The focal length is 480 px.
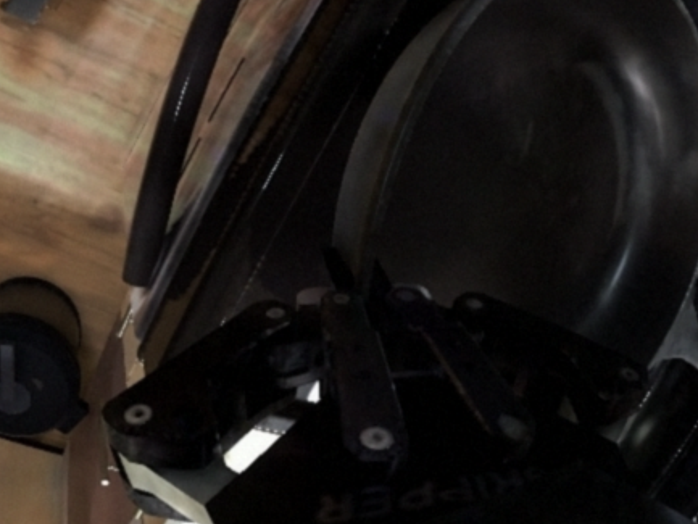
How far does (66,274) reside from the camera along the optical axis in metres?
1.019

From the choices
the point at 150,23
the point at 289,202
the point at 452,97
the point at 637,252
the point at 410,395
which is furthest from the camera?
the point at 150,23

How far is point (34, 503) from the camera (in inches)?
33.30

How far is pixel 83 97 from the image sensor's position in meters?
0.901

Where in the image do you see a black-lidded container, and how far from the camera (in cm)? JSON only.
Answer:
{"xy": [33, 363], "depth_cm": 77.1}

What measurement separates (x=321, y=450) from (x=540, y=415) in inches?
1.88

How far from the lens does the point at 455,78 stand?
7.66 inches

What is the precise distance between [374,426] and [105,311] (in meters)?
1.199

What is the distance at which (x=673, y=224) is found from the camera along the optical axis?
27.5 cm

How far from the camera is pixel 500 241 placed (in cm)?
24.5

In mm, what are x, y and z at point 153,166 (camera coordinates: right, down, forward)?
(-112, -57, 257)

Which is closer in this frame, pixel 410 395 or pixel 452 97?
pixel 410 395

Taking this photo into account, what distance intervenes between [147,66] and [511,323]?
1060 mm

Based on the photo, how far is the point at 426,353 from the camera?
0.346 feet

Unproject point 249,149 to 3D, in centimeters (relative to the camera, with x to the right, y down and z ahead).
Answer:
(-5.0, -5.8, 23.5)

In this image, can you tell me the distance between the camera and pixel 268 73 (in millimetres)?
245

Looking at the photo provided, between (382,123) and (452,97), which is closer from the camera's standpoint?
(382,123)
